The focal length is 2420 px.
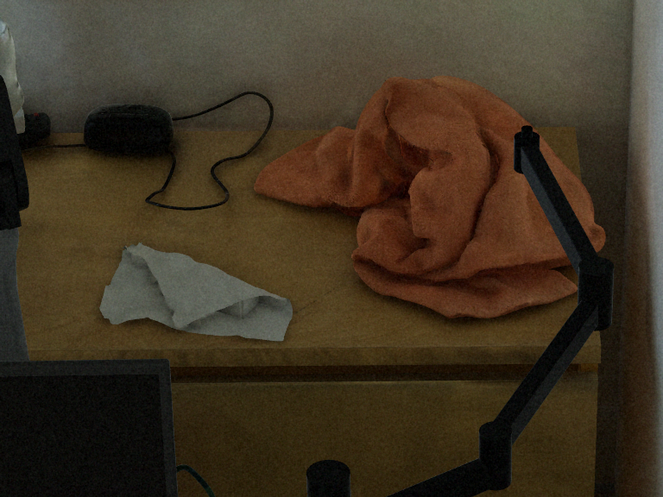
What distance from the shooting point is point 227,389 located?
255.6 cm

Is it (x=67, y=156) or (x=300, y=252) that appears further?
(x=67, y=156)

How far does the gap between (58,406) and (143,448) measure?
71 mm

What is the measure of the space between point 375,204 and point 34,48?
1.617ft

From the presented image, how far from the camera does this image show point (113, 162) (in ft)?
9.420

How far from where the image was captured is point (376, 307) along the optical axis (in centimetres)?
258.6

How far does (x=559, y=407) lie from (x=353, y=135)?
436mm

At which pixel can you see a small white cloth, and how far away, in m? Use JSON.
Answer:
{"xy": [143, 272], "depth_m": 2.652}

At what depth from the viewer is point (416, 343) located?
8.282ft

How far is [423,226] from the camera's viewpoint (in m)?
2.591

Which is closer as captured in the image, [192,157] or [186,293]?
[186,293]

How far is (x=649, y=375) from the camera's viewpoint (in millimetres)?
2671

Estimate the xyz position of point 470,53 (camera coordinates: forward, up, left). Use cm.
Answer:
(293.3, 23.6, -16.9)

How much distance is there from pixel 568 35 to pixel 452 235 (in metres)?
0.446

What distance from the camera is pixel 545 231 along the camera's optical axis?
2598 mm

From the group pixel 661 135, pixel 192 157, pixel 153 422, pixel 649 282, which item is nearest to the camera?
pixel 153 422

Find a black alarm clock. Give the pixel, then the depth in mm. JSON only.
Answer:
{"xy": [155, 124], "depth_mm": 2872}

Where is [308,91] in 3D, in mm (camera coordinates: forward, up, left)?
(2958, 193, 28)

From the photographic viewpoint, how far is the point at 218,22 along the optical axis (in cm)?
290.8
